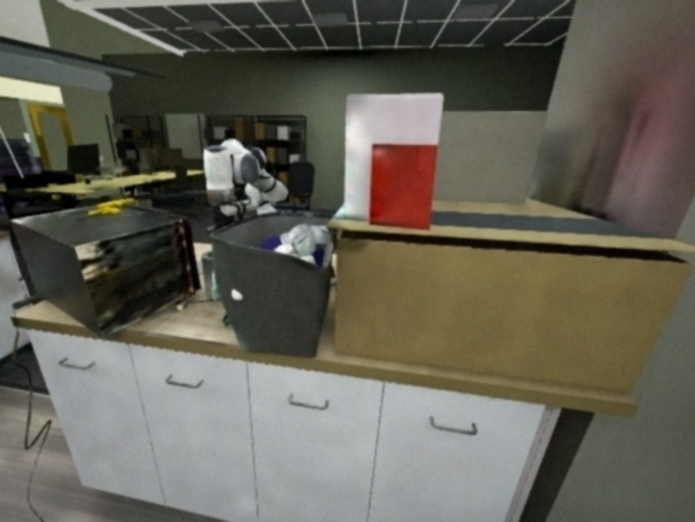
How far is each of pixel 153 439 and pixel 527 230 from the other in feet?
4.171

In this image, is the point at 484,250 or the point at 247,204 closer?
the point at 484,250

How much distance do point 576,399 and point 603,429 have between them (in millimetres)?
263

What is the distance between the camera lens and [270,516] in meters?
1.061

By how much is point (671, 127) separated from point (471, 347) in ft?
2.093

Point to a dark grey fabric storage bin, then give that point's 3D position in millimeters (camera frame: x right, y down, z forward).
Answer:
(268, 288), at (-185, 60, 691)

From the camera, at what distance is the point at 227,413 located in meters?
0.914

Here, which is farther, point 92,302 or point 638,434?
point 638,434

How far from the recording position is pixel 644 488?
979 millimetres

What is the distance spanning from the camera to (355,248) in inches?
27.82

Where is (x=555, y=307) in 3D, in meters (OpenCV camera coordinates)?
(0.430, 0.097, 0.720)

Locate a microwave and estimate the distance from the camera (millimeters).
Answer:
(93,255), 716 millimeters

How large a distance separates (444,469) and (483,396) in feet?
0.880

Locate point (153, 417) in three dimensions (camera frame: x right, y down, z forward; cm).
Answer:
(-64.0, 51.0, 95.5)

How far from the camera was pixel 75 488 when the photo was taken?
119.5 cm

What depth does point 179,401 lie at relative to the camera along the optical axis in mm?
918

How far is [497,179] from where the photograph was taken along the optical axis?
3.716 ft

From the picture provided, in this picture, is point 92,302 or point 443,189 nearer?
point 92,302

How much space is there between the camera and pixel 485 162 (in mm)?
1117

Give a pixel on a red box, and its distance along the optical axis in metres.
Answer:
[390, 206], 0.696 metres

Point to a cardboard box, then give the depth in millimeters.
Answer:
(502, 280), 707 millimeters
